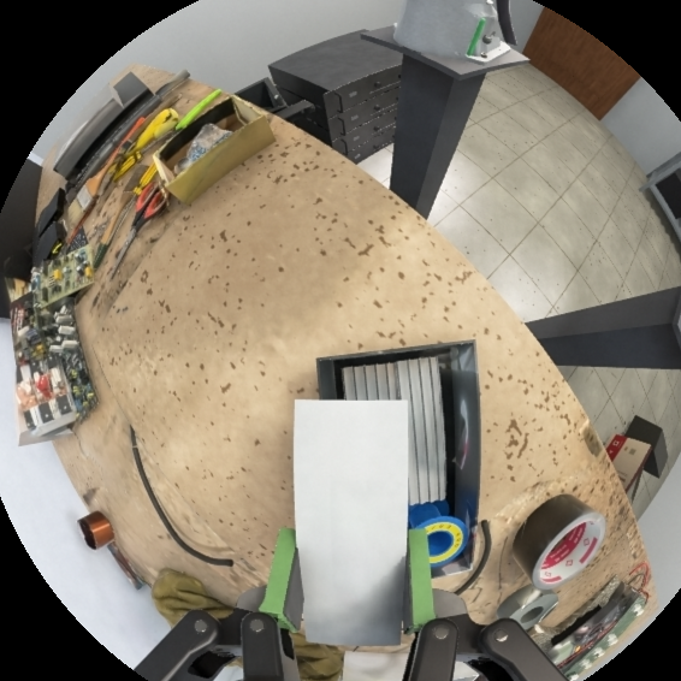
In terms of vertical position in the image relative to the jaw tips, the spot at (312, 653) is further down.
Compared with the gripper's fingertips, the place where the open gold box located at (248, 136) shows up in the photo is higher.
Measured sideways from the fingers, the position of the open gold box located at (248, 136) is 111 millimeters left.
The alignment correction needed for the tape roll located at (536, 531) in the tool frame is 168 millimeters right and 113 millimeters down.
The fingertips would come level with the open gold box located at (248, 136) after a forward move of 182 millimeters.
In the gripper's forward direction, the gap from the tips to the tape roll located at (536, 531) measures 57 millimeters.
